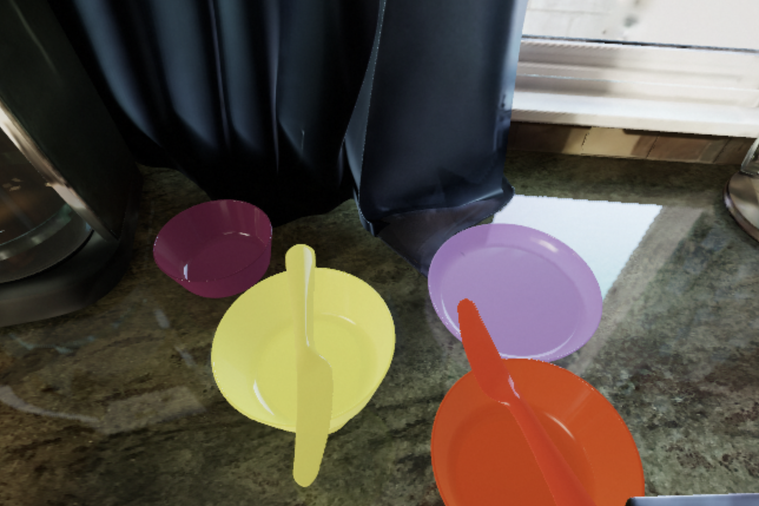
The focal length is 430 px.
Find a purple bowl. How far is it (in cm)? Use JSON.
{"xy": [213, 248], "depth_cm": 51.0}
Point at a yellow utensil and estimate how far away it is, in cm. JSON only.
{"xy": [322, 382], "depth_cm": 26.7}
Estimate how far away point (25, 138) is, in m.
0.35
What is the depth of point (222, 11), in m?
0.47
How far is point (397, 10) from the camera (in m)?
0.41
